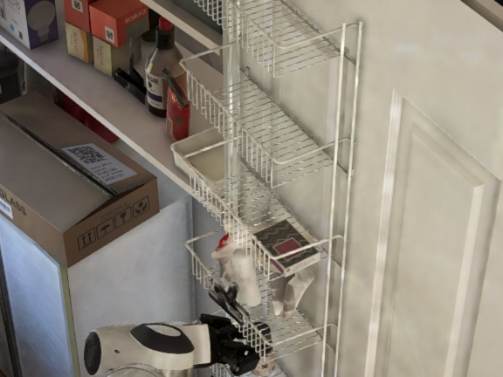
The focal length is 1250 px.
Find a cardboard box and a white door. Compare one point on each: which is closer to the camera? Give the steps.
Cardboard box: at (72, 168), depth ≈ 293.3 cm
White door: at (450, 147), depth ≈ 159.5 cm
Depths: 159.5 < 293.3
Closer to the camera: white door
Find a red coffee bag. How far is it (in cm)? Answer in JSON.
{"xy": [178, 100], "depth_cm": 248.0}
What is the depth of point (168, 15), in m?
2.247
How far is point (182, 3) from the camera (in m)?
2.237
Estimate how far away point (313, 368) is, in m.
2.196
